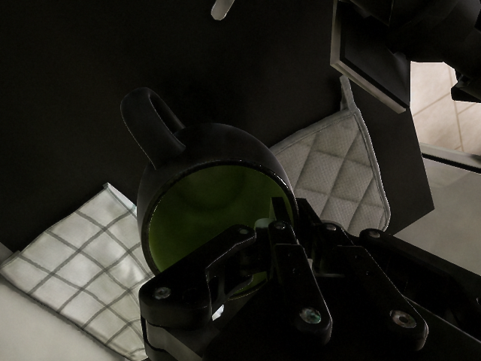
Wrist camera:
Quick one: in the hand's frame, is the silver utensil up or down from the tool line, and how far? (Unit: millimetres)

155 millimeters up

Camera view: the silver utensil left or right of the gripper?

left

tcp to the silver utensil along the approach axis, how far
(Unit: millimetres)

137 millimeters

